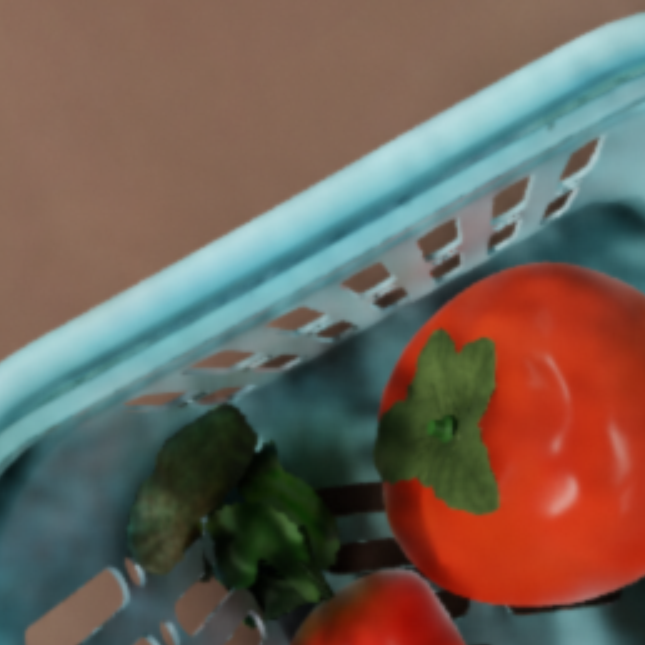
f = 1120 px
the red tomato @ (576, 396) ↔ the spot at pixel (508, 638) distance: 12 cm.
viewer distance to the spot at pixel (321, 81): 34 cm.
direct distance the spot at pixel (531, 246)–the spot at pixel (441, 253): 8 cm.
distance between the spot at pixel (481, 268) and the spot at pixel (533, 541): 10 cm.
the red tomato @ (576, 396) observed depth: 24 cm.
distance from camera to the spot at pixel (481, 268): 33 cm.
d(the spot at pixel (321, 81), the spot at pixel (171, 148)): 5 cm.
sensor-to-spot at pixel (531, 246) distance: 33 cm.
